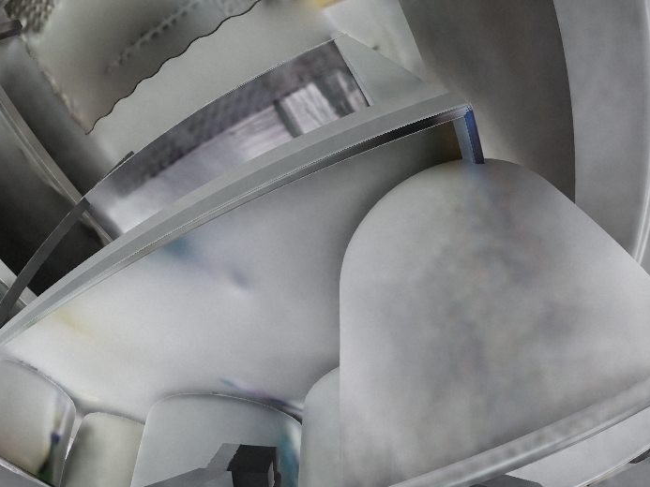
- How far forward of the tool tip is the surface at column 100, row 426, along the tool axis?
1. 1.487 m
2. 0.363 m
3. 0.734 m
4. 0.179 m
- 4.
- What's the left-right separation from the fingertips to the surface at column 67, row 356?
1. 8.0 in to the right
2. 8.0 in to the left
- 2.
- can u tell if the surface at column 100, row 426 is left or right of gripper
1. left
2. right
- 1.
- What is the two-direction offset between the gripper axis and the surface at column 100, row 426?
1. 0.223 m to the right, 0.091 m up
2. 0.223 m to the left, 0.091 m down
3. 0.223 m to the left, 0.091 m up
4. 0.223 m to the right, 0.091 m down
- 2.
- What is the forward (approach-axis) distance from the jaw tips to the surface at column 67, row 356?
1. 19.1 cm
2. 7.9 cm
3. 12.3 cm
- 3.
